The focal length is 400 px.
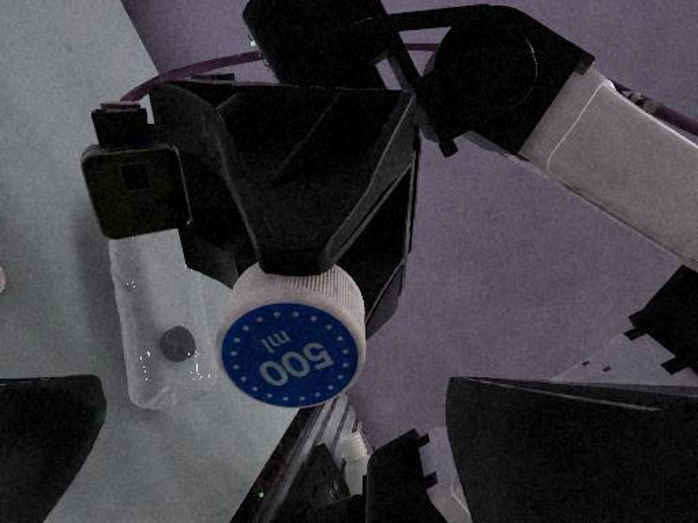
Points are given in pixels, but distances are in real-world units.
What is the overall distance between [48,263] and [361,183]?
28.2 centimetres

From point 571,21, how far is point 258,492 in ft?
2.294

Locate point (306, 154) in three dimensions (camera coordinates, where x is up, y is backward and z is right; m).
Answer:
(0.030, -0.111, -0.012)

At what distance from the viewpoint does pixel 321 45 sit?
0.208m

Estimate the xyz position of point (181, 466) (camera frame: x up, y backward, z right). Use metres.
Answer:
(-0.154, -0.302, -0.126)

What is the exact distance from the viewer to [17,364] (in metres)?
0.231

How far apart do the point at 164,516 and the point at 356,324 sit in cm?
28.2

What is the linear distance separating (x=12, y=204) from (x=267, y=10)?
221mm

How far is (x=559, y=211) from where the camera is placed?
57.6 cm

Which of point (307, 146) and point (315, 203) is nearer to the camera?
point (315, 203)

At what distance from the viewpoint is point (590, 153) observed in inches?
8.54

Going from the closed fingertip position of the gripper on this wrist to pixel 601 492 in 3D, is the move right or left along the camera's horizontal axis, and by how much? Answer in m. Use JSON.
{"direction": "right", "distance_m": 0.039}

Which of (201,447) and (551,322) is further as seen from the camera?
(551,322)

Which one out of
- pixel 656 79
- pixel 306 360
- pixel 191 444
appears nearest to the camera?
pixel 306 360

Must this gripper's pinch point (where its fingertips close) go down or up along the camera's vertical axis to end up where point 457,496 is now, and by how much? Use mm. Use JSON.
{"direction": "down", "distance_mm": 149}

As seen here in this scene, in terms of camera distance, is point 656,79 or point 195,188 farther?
point 656,79

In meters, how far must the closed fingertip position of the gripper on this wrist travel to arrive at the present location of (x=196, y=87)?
0.116

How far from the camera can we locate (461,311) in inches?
24.28

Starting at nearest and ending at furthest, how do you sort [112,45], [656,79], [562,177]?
[562,177]
[112,45]
[656,79]

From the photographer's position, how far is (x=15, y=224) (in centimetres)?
27.1

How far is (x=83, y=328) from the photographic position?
0.281m

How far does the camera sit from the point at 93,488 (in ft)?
0.779

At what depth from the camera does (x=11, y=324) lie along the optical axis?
9.39 inches

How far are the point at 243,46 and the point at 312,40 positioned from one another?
491mm

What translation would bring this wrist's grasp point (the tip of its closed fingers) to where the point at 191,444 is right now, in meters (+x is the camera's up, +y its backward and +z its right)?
(-0.123, -0.235, -0.109)

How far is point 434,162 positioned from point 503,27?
419mm

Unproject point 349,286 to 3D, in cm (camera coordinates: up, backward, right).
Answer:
(-0.5, -8.3, 0.0)
